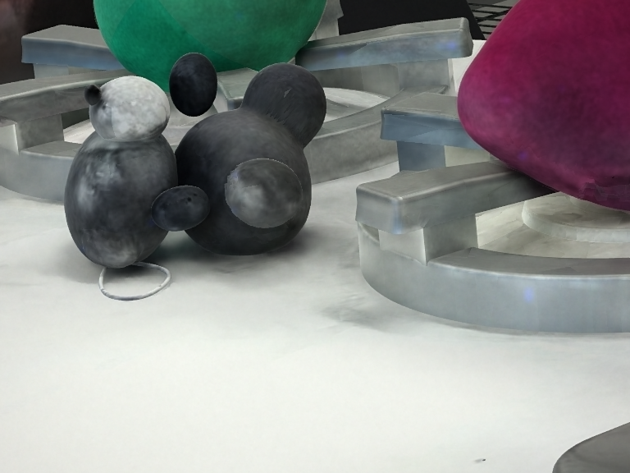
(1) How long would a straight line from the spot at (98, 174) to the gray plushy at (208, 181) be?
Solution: 2.5 cm
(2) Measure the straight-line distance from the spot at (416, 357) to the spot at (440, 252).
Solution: 3.2 cm
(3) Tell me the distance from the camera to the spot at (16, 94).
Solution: 65.9 cm
